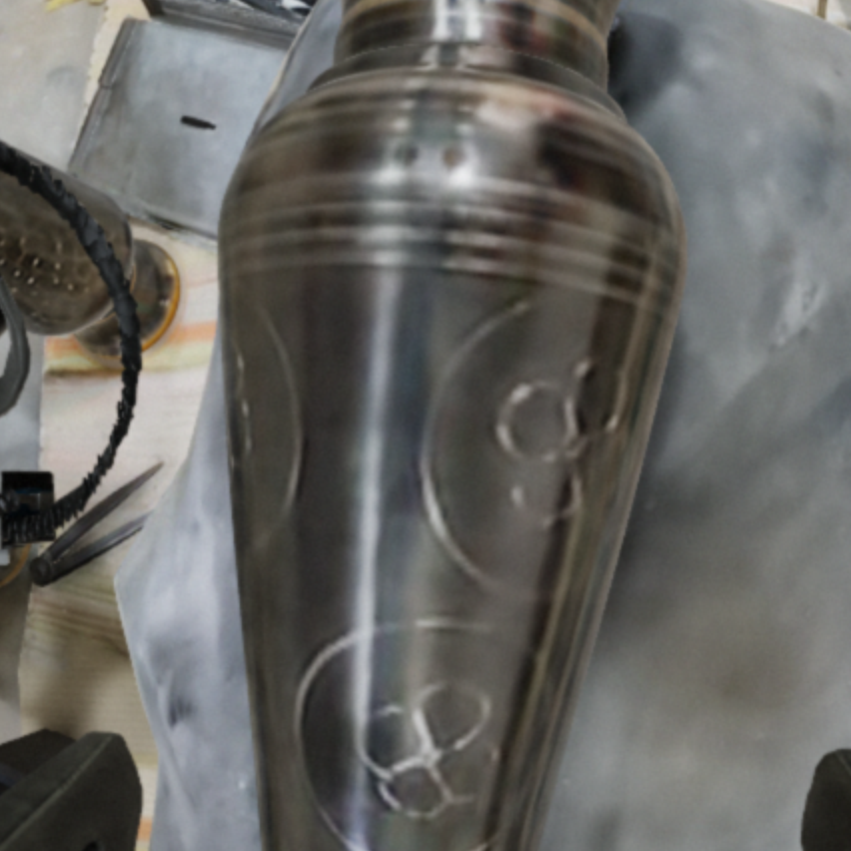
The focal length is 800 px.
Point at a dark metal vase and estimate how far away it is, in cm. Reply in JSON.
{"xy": [464, 184], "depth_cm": 11.0}
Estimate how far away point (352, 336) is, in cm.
11.7
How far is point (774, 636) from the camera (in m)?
0.200
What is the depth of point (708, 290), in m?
0.176
